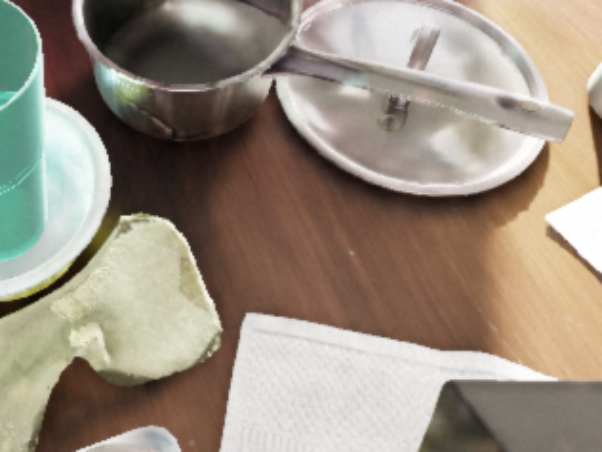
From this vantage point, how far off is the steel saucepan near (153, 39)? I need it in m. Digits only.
0.48
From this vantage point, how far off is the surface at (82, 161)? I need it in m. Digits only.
0.37
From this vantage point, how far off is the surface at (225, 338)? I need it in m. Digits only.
0.39
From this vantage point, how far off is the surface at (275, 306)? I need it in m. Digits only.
0.41
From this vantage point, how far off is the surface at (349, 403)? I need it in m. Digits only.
0.39
